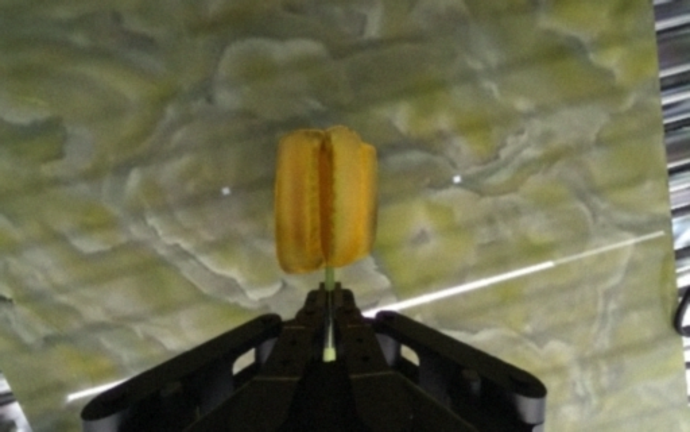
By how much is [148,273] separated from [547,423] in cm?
40.2

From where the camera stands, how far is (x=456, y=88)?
0.613 feet

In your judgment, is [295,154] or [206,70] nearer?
[295,154]

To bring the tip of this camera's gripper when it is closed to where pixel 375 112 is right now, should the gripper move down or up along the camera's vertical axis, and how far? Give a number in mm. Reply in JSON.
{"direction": "up", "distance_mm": 137}

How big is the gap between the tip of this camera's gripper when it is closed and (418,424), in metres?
0.094

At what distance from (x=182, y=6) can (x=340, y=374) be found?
25.3 cm

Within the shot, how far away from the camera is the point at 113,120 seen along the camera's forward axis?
0.174 m

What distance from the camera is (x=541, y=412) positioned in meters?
0.061

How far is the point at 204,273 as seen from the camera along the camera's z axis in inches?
7.56

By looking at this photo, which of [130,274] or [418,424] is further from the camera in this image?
[130,274]

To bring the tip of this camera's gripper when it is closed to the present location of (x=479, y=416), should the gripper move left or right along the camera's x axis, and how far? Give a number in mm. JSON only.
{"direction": "right", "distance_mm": 46}

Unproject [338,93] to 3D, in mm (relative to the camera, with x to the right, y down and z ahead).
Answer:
(-5, -97, 182)

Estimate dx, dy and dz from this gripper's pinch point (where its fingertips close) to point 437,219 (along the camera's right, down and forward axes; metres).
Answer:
(0.089, -0.051, 0.054)

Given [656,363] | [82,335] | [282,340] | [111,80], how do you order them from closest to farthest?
[282,340] → [111,80] → [82,335] → [656,363]

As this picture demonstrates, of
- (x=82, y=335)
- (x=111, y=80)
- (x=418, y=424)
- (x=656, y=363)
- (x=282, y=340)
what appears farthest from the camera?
(x=656, y=363)

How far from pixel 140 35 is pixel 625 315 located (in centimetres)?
48.3

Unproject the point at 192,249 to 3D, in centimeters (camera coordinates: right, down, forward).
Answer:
(-12.6, 2.7, 18.9)

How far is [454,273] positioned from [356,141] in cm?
16.3

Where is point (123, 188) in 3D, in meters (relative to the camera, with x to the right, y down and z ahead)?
(-0.174, -0.022, 0.180)

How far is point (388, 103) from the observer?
18.5cm

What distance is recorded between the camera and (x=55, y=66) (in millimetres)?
168

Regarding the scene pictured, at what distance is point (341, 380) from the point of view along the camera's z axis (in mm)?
68

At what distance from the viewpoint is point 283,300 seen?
0.199m

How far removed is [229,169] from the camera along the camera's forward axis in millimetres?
183

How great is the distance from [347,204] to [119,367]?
10.04 inches
